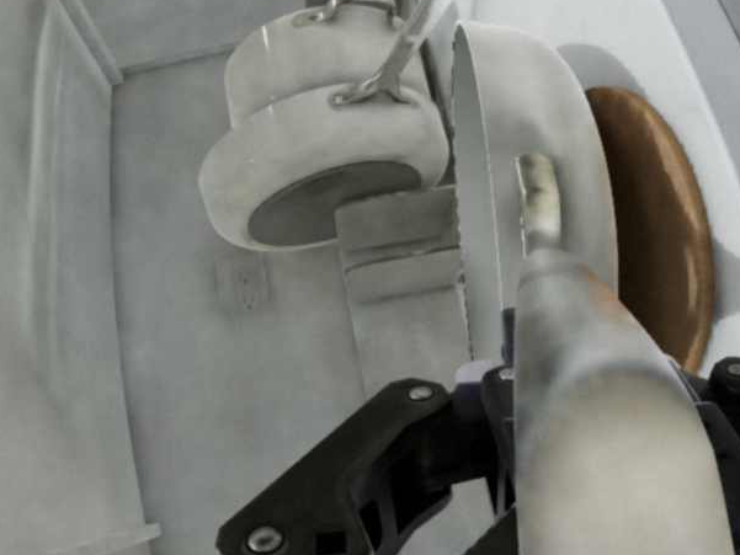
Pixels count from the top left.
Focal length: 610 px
(1) Depth reading at the pan @ (x=640, y=538) (inches)? Digits only.
Solution: 0.9
(2) Depth reading at the spot at pixel (x=218, y=134) (inches)? Digits only.
Solution: 37.7
(3) Depth reading at the spot at pixel (x=723, y=263) (inches)? Digits only.
Solution: 9.0
